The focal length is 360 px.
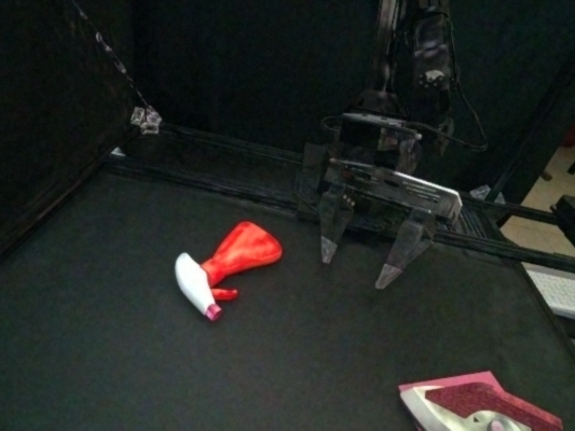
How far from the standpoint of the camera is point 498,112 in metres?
0.690

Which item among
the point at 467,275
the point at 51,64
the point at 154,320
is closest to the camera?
the point at 154,320

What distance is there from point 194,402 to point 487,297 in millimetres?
442

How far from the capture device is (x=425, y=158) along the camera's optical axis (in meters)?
0.793

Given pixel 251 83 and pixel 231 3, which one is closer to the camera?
pixel 231 3

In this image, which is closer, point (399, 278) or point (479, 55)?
point (399, 278)

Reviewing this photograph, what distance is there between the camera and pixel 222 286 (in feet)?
1.494

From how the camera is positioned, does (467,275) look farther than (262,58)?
No

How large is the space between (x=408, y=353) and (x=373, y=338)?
1.71 inches

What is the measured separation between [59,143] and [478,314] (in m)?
0.646

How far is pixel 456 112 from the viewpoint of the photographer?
27.79 inches

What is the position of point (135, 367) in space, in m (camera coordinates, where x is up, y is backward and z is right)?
(-0.149, -0.351, -0.149)

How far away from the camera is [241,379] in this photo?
1.190ft

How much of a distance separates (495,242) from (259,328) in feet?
1.534

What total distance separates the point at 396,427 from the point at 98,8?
67.5 centimetres

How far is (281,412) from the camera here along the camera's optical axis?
0.345m

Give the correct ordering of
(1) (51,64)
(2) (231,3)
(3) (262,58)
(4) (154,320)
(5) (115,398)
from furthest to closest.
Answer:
(3) (262,58)
(2) (231,3)
(1) (51,64)
(4) (154,320)
(5) (115,398)

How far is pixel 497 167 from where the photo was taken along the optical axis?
0.765 metres

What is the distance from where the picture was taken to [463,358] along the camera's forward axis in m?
0.440

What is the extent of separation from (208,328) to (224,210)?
8.82 inches

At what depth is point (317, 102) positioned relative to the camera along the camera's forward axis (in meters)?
0.757

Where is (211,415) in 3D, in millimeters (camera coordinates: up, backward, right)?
(-185, -331, -70)

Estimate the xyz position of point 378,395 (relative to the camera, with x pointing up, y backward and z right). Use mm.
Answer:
(-192, -378, 96)
